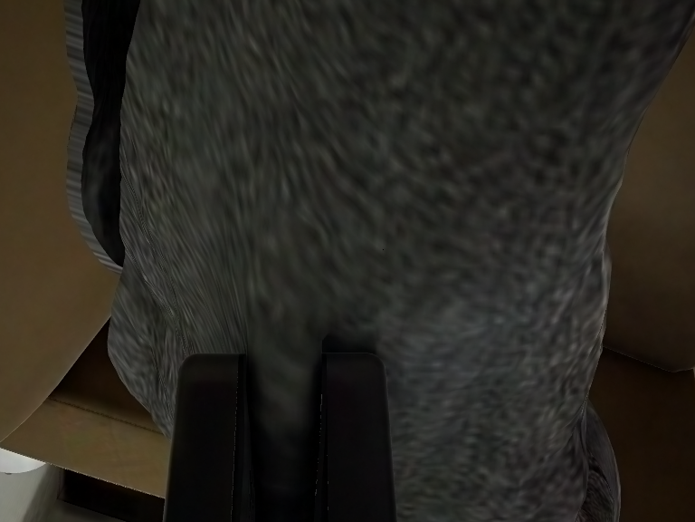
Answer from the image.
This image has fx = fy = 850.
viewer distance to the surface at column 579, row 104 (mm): 82
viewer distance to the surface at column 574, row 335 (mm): 99
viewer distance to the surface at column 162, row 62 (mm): 105
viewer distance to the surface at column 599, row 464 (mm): 190
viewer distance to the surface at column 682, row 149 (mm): 653
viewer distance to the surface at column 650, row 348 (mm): 827
